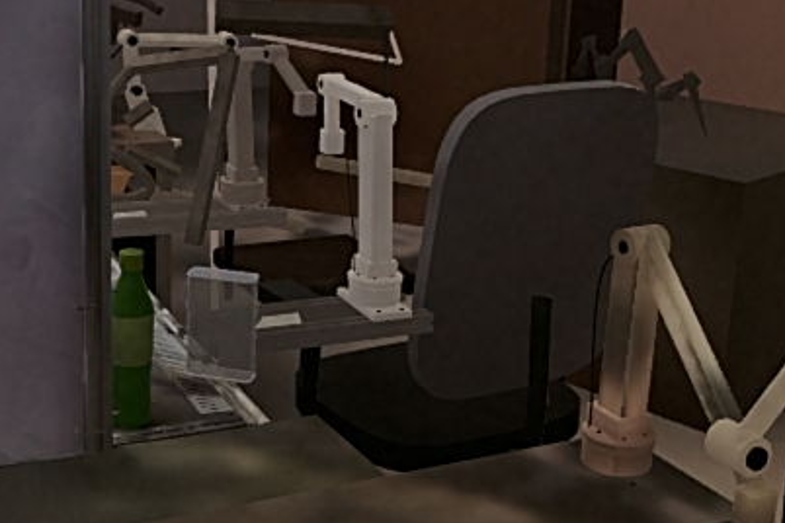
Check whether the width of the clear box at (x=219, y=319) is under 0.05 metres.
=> no
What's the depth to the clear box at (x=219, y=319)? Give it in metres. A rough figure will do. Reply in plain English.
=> The range from the camera to the clear box at (x=219, y=319) is 1.9 metres.
